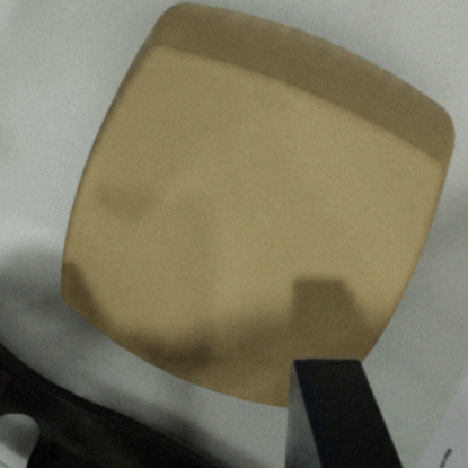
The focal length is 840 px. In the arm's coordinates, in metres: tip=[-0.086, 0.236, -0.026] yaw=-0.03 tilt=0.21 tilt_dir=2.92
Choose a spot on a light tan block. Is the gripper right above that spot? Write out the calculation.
Light tan block: at (294, 185)
Going straight down, the gripper lands at: (193, 298)
Error right in the picture: about 0.013 m
Error up in the picture: about 0.018 m
Picture right, in the arm's axes = (cos(yaw), sin(yaw)) = (cos(-0.03), sin(-0.03)) = (1.000, -0.030)
Picture up, in the arm's axes = (-sin(yaw), cos(yaw)) = (0.030, 1.000)
Move = error right * picture right + error up * picture up = 0.013 * (1.000, -0.030) + 0.018 * (0.030, 1.000) = (0.014, 0.018) m
Goal = tip + move = (-0.086, 0.236) + (0.014, 0.018) = (-0.072, 0.254) m
Distance to move = sqrt(0.014^2 + 0.018^2) = 0.023 m
Lined up (within 0.02 m)? 0.023 >= 0.02, so no
